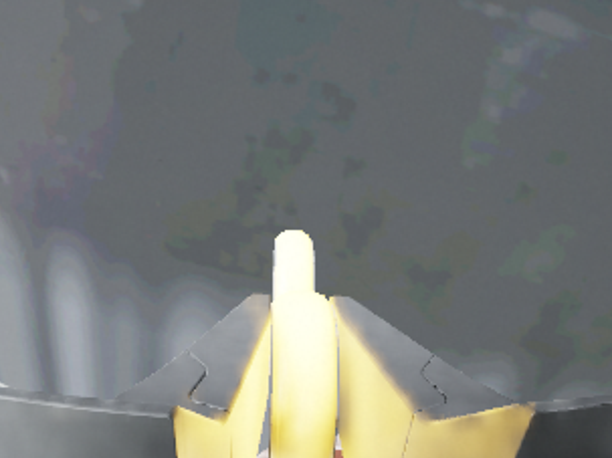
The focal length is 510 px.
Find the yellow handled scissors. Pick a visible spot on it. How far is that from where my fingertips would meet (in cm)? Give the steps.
Where the fingertips would meet: pixel (295, 318), depth ≈ 11.1 cm
Yellow handled scissors: pixel (289, 412), depth ≈ 8.6 cm
Forward = object depth − fingertip depth = 8.6 − 11.1 = -2.5 cm
Right of the fingertips ≈ -0.2 cm
Down from the fingertips ≈ 1.3 cm
Total distance = √(forward² + right² + down²) = √((-2.5)² + (-0.2)² + 1.3²) = 2.8 cm
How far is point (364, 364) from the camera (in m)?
0.08
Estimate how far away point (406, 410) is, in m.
0.06
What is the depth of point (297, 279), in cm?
13.2
